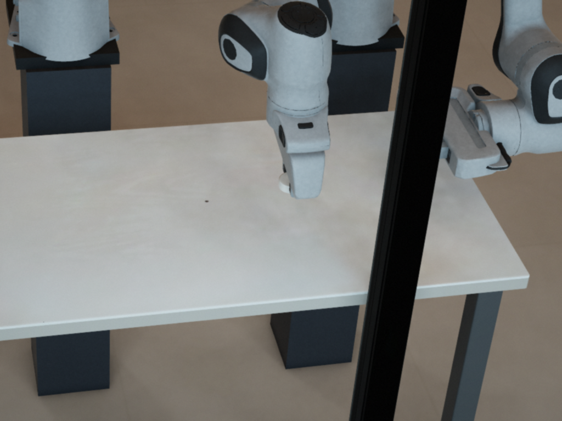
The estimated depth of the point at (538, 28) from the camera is 2.20 metres.
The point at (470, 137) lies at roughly 2.13 metres from the camera.
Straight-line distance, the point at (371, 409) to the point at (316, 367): 0.84 metres.
